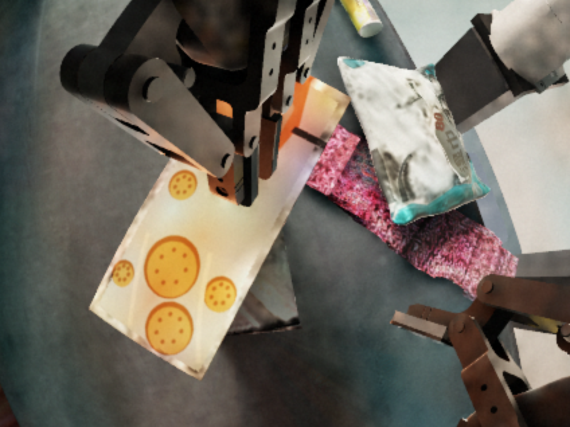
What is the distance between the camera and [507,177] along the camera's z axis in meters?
1.272

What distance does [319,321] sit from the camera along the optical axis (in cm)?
36.3

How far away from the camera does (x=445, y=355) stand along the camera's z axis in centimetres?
37.3

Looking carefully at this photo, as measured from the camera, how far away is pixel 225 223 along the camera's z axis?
0.689 ft

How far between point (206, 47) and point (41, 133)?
420 mm

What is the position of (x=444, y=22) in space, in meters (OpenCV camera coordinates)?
(0.818, -1.005, 1.380)

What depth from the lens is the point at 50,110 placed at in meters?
0.360

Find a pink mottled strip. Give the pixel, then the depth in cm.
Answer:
(451, 236), 39.5 cm

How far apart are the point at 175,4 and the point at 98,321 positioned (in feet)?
1.233

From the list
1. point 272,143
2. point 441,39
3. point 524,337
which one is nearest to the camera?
point 272,143

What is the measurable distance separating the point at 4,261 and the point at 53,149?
16.2 cm

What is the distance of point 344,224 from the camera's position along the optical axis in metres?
0.384

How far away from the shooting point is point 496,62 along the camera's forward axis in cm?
46.6

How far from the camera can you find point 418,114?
37.3 centimetres

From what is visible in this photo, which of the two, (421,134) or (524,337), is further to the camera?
(524,337)

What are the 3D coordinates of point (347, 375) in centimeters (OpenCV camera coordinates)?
(7.2, 19.3, 35.6)

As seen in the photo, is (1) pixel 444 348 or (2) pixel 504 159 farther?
(2) pixel 504 159

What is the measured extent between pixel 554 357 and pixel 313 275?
1692 mm
